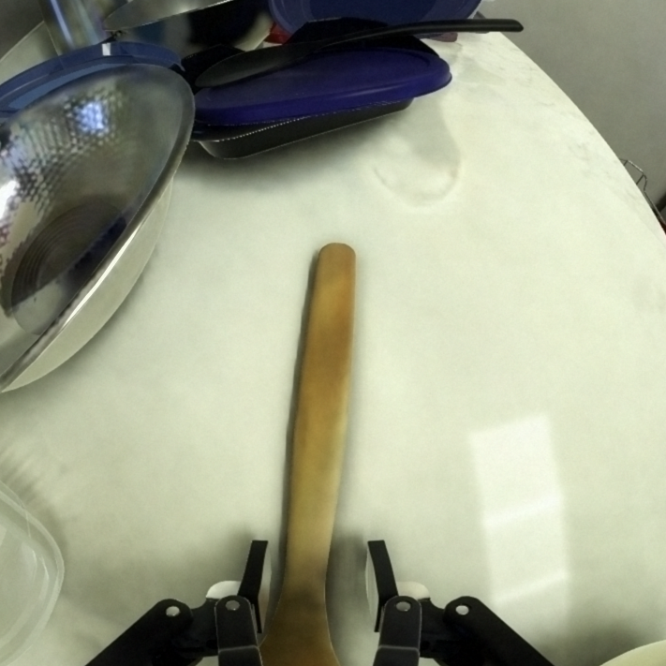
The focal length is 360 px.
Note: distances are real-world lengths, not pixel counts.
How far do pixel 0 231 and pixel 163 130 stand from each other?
0.177 m

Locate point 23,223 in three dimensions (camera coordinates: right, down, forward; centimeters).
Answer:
(-25.7, -9.5, 21.8)

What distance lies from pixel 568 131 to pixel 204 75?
1.104 feet

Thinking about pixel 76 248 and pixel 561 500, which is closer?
pixel 561 500

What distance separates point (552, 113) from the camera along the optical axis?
277 millimetres

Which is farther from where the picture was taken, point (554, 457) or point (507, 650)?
point (554, 457)

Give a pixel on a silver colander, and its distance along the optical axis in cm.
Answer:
(51, 226), 22.4 cm

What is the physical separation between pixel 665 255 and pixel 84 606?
485mm

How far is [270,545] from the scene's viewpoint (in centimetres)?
15.0

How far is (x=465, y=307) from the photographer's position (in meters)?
0.195

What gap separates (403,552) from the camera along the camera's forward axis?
0.148m

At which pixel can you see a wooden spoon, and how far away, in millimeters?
[285,652], 121 millimeters

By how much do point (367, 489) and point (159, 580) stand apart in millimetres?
118

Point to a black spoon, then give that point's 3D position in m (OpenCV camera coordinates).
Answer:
(237,67), at (-0.077, -0.222, 0.241)

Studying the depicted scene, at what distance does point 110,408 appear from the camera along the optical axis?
0.572 ft

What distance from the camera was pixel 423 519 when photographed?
154mm

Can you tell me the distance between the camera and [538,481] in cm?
15.8

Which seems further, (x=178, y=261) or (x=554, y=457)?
(x=178, y=261)

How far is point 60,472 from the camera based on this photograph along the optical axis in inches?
6.26

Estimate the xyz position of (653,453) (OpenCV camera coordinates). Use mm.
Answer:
(203, 73, 158)
